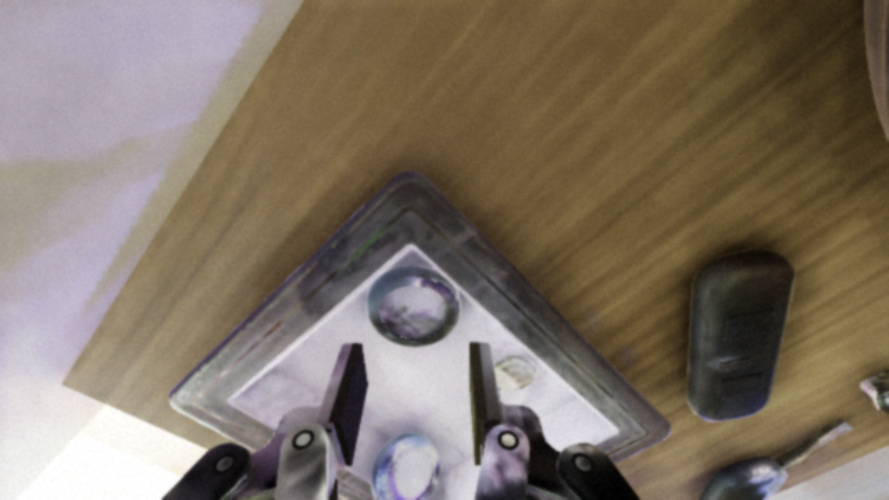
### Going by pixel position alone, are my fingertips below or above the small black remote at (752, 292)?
The fingertips appear below the small black remote at (752, 292) in the image.

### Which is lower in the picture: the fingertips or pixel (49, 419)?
In the picture, pixel (49, 419) appears lower than the fingertips.

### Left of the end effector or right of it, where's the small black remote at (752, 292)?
My answer: right.

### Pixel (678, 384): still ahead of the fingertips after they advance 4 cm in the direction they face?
no

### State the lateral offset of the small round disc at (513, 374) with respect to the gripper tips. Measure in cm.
Should be 4.2 cm right.

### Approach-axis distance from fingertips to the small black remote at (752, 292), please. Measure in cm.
0.8 cm more.

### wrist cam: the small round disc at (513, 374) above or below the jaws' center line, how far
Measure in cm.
2.4 cm down.

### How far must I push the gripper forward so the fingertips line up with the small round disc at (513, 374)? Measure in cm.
Something like 1.4 cm.

